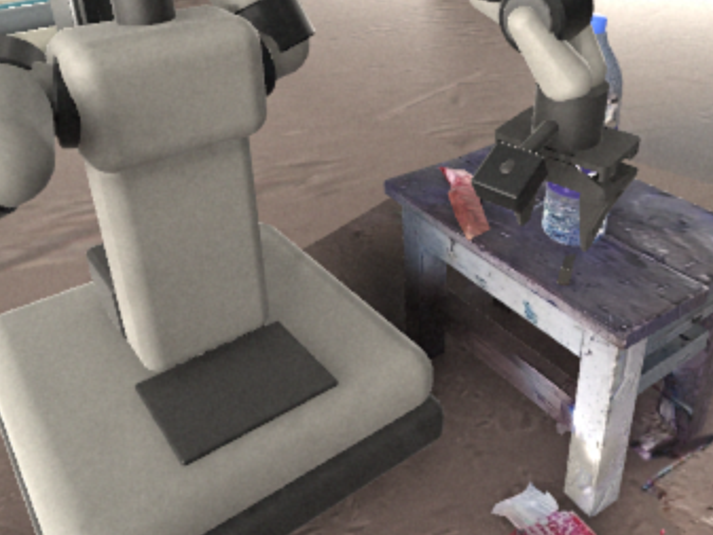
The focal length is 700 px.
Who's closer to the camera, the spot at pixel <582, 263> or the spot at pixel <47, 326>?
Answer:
Should be the spot at pixel <582, 263>.
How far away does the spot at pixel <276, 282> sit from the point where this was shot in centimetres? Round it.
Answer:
Around 106 cm.
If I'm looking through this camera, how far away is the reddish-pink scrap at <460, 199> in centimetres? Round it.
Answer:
The reddish-pink scrap at <460, 199> sits about 93 cm away.
